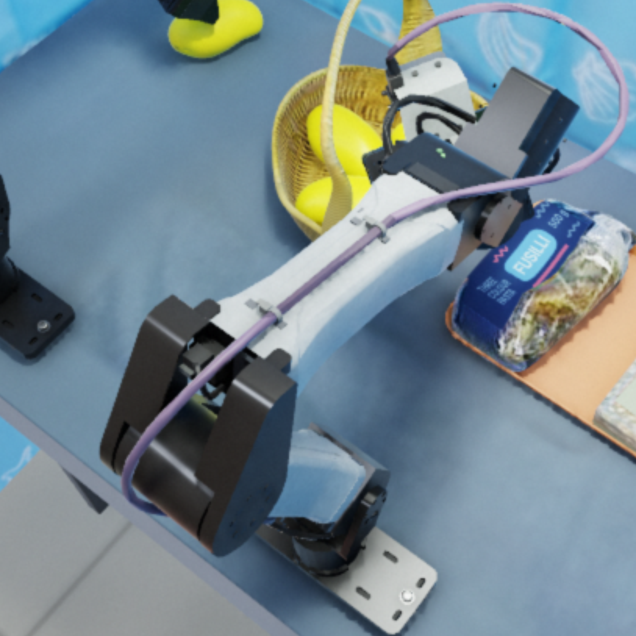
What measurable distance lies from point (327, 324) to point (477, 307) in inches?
18.31

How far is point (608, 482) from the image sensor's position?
966mm

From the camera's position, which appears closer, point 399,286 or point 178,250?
point 399,286

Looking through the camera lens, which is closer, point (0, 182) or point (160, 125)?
point (0, 182)

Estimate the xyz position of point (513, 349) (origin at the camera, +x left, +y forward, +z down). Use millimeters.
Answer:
(-190, 997, 30)

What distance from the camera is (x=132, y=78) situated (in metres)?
1.270

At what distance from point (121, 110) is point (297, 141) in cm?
22.9

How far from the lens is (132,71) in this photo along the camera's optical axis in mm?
1277

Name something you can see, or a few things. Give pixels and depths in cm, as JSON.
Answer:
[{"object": "blue bag", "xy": [532, 277], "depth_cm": 101.1}]

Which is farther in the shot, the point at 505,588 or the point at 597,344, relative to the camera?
the point at 597,344

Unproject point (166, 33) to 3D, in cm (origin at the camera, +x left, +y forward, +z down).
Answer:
(19.2, 130.6, -36.0)

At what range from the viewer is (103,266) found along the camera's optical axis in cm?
113.0

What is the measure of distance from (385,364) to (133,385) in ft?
1.639

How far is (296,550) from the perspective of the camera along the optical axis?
916 mm

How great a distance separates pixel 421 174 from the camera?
661mm

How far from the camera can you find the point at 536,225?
3.463 ft

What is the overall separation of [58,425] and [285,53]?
1.777ft

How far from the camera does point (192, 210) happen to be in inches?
45.71
